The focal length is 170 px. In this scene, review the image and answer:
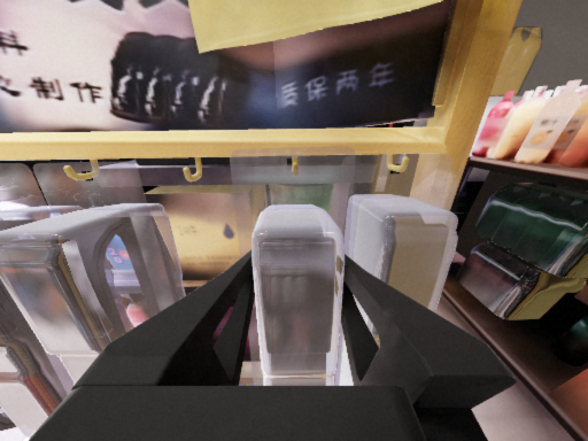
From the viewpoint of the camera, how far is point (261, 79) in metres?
0.165

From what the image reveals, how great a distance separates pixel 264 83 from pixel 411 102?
0.424 ft

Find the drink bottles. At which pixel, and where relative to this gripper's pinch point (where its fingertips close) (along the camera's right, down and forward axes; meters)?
(567, 114), offset (1.038, -0.426, 0.546)

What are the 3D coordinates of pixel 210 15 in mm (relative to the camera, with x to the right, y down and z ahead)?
(-67, -166, 141)

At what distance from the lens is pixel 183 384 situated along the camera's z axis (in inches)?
1.69

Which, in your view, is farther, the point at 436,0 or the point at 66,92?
the point at 66,92

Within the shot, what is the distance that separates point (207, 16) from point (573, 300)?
5.352ft

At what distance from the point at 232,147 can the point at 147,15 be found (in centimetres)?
14.6

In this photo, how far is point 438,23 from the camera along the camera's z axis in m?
0.122

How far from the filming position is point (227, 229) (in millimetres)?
326

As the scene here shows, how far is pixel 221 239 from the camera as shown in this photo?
0.336m

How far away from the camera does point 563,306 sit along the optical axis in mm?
850

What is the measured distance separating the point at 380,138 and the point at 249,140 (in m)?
0.103

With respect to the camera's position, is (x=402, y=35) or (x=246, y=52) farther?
(x=246, y=52)

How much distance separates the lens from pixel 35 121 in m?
0.156

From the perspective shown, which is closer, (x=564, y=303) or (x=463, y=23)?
(x=463, y=23)

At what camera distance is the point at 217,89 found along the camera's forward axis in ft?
0.544

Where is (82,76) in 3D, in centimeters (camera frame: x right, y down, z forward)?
(-18.8, -12.8, 15.5)
